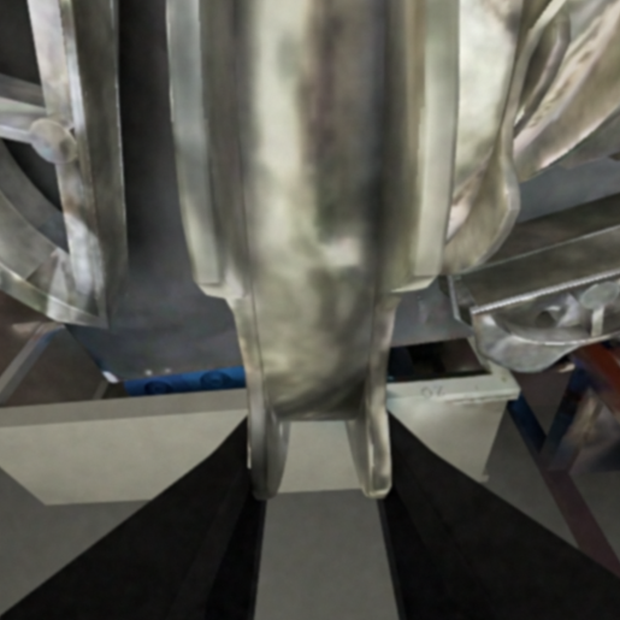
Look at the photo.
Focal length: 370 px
**Question:** If I'm looking through this camera, how far away is the curved grey metal bracket @ (303, 193)? Tell me briefly.
**Answer:** About 5.6 cm.

**Question:** Tell me if point (49, 226) is nearer to the camera than 14 cm.
**Answer:** Nope.

**Question:** Let me know whether point (306, 600) is farther from the camera than 240 cm.
**Answer:** Nope.

**Question:** How far is point (443, 241) from where the picture was taken? Tell me briefly.
**Answer:** Roughly 4.1 cm from the viewpoint.

**Question:** Which is further off, point (508, 322) or point (299, 500)? Answer in a sentence.
**Answer:** I think point (299, 500).

